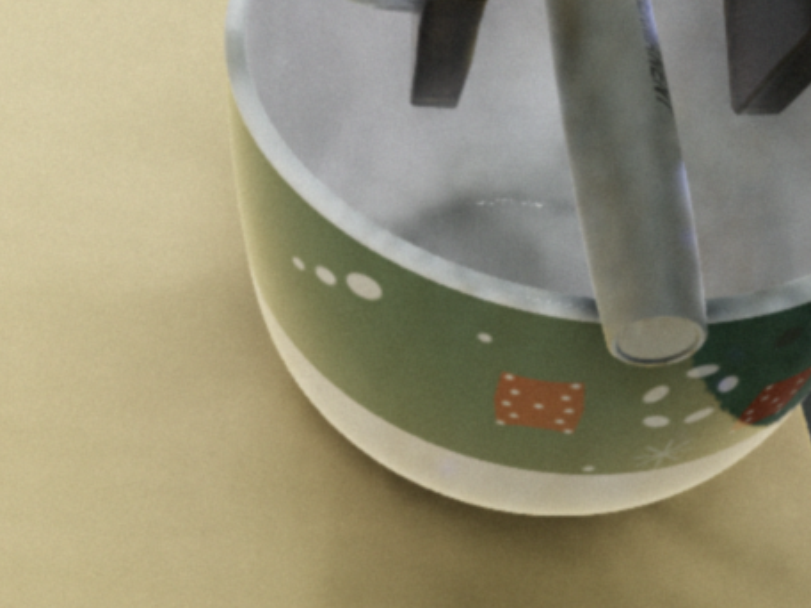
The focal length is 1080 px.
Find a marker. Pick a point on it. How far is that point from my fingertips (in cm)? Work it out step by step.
Where the fingertips would meet: pixel (587, 56), depth ~ 17.0 cm
Marker: pixel (582, 25), depth ~ 15.3 cm
Ahead = object depth - fingertip depth = 15.3 - 17.0 = -1.7 cm
Right of the fingertips ~ -0.4 cm
Down from the fingertips ~ -0.1 cm
Distance = sqrt(ahead**2 + right**2 + down**2) = sqrt((-1.7)**2 + (-0.4)**2 + (-0.1)**2) = 1.7 cm
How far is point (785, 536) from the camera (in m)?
0.217
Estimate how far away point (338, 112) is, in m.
0.238
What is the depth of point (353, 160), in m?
0.246
